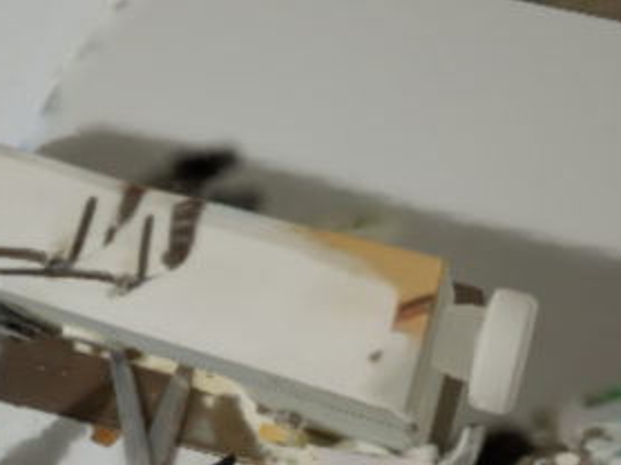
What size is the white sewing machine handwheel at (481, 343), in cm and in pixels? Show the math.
Real span ≈ 6.5 cm
Opposite edges: (469, 394), (494, 293)
Span in the image = √((494 - 469)² + (394 - 293)²) = 104 px
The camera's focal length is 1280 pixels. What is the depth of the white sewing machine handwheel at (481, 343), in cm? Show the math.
Depth = focal length · real span / span in the image = 1280 · 6.5 / 104 = 80.0 cm
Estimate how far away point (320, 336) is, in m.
0.761
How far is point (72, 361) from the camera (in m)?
1.006
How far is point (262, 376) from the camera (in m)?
0.802
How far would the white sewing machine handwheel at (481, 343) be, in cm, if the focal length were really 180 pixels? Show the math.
Depth = focal length · real span / span in the image = 180 · 6.5 / 104 = 11.2 cm
